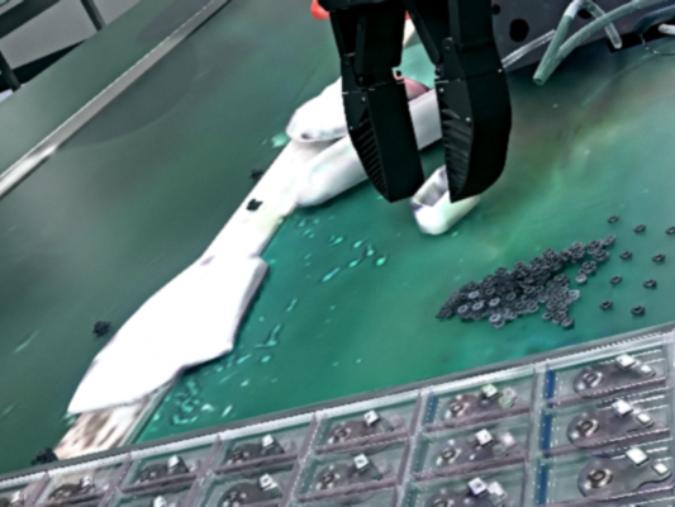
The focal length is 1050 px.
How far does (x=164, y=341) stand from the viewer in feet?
1.874

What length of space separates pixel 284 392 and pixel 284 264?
144 mm

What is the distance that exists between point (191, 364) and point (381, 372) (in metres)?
0.123

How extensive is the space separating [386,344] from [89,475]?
5.76 inches

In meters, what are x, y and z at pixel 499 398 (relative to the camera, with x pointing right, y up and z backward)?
(0.060, -0.054, -0.391)

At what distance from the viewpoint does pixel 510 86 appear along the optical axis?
0.712 metres

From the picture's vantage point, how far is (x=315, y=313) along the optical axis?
54.0 centimetres

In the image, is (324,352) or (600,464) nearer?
(600,464)

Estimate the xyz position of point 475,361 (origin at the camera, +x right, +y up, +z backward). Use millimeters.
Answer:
(57, -45, -435)

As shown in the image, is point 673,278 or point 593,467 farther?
point 673,278

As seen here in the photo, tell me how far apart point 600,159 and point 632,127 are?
3.3 cm

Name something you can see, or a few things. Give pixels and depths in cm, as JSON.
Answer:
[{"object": "thin curved tube", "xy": [603, 20], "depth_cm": 57.7}, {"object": "white folded cloth", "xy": [171, 340], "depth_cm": 56.9}, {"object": "white rounded cylinder", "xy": [337, 157], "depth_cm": 66.5}]

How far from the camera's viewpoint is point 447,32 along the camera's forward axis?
0.517 m

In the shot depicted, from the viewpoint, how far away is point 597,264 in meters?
0.461

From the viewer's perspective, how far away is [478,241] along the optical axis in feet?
1.742

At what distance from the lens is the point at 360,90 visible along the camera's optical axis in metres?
0.561

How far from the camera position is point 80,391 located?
56.9 centimetres

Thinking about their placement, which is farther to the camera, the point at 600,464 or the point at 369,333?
the point at 369,333
